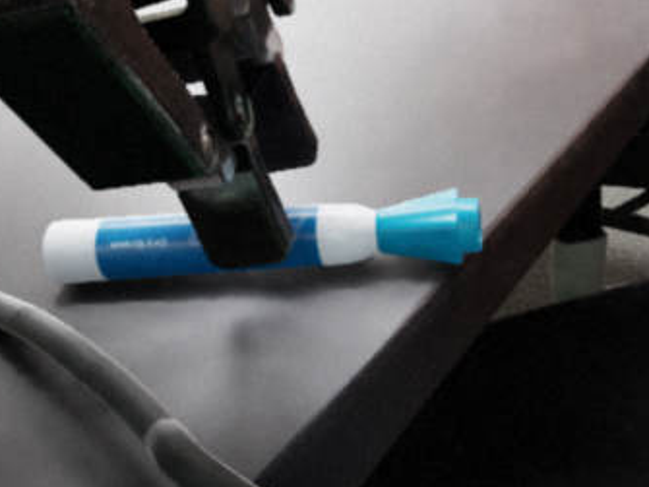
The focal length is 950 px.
1. Is the spot at x=549, y=392 nearer to the point the photo was taken from than the spot at x=28, y=431? Yes or no?
no
2. Range to the spot at x=560, y=400? Reply in plain English.
Approximately 67.1 centimetres.
3. distance from camera to the spot at x=61, y=245? Reply in plain English.
The camera is 28.2 centimetres from the spot at x=61, y=245.
4. How far away does the spot at x=124, y=406 sit from the point where this was shot? Reply in plain English.
I'd estimate 21.1 centimetres.
5. From the spot at x=132, y=183, how far is the spot at x=61, y=245? Reply in plain English.
Around 8.2 centimetres, point to point.
